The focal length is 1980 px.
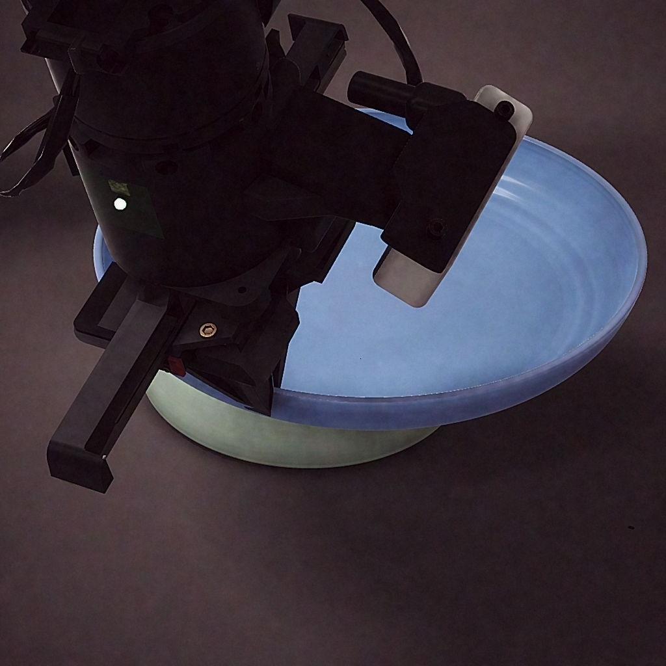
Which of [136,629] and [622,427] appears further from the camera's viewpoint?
[622,427]

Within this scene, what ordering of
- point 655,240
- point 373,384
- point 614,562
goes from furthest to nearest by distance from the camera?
1. point 655,240
2. point 614,562
3. point 373,384

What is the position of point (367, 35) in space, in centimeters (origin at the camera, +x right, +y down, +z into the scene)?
(1.8, -15.9, 105.4)

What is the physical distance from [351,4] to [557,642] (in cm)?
48.9

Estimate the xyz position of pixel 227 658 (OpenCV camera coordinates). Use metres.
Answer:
(-0.036, 0.113, 0.683)

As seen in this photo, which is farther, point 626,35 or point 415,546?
point 626,35

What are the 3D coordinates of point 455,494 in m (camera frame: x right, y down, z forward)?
(0.047, 0.062, 0.755)

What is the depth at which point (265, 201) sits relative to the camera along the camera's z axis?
525 millimetres

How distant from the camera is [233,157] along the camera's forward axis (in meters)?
0.52

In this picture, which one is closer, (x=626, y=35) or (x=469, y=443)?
(x=469, y=443)

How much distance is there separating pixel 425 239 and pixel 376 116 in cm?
28.1

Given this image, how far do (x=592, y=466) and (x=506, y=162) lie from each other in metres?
0.26

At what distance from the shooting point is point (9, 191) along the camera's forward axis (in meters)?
0.50

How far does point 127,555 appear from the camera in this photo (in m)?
0.72

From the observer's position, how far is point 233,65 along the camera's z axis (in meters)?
0.49

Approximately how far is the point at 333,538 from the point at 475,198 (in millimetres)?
243

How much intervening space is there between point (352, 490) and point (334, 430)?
0.02 m

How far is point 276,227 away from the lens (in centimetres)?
54.7

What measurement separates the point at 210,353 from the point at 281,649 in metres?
0.17

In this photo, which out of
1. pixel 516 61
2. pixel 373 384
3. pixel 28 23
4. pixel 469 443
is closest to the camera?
pixel 28 23

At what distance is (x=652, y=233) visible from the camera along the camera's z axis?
2.967 feet

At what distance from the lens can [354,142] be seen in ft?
1.73

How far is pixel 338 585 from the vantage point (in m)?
0.71
